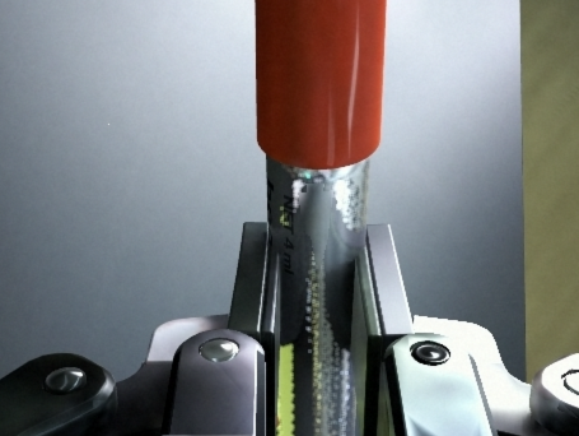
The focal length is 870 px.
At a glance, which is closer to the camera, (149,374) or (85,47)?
(149,374)

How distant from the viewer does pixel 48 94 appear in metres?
0.347

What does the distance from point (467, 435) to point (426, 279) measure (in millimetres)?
345

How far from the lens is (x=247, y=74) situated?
41.0 centimetres

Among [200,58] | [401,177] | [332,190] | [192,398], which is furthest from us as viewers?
[401,177]

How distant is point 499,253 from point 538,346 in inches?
47.02

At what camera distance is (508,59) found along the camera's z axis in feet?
1.749

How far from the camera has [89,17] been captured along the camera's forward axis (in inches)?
14.51

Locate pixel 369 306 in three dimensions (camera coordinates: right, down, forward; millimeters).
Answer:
(12, 13, 129)

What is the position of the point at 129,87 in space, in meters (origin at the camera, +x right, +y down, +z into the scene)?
(-0.068, -0.056, 0.370)

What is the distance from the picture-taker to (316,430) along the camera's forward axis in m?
0.164

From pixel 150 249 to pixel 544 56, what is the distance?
1673mm

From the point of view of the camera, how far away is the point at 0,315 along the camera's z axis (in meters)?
0.312

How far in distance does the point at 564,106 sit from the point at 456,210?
1.502 m

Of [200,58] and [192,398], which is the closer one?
[192,398]

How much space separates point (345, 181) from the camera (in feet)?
0.437

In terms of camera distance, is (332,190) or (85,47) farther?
(85,47)

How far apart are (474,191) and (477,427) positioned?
391 millimetres

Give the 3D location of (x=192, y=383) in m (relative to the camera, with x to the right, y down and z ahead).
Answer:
(-0.012, 0.020, 0.107)

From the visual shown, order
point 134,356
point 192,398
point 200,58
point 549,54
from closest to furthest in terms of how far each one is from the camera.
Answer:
point 192,398
point 134,356
point 200,58
point 549,54

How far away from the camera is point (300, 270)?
0.143 meters

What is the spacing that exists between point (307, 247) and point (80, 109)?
23.7cm

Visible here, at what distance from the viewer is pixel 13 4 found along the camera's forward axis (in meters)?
0.349
